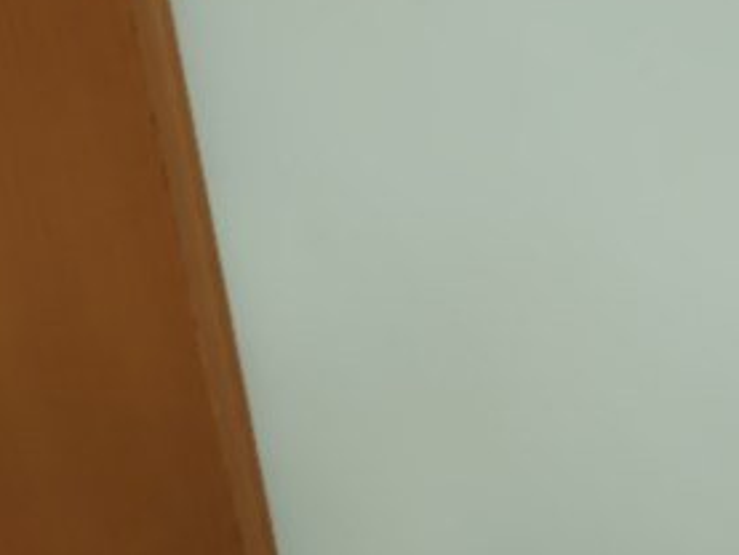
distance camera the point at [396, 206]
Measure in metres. From where the picture was taken, the point at [396, 206] is about 1.59 m away.
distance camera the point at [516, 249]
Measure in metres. From where the picture was taken, the point at [516, 249] is about 1.55 m away.
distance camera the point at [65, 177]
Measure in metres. From where the picture was taken, the point at [65, 177] is about 2.18 m away.
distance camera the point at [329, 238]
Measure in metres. From where the picture was taken, the point at [329, 238] is about 1.65 m away.
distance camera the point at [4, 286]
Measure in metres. From where the picture was taken, the point at [4, 286] is about 2.30 m away.
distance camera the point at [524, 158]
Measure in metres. From where the picture was taken, the point at [524, 158] is about 1.49 m away.
